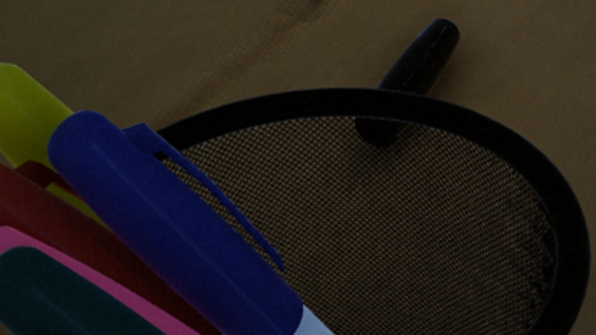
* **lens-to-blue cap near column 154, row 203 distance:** 231 mm
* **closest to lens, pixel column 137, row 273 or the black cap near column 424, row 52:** Pixel column 137, row 273
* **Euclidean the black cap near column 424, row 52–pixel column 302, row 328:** 200 mm
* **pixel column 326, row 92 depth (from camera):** 276 mm
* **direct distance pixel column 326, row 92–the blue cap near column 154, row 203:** 56 mm
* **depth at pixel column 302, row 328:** 255 mm
